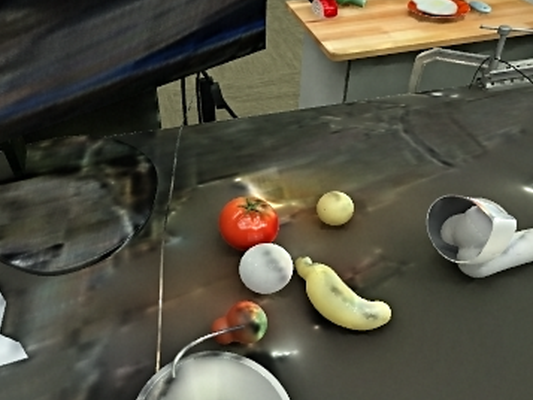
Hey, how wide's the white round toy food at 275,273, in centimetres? 4.8 cm.
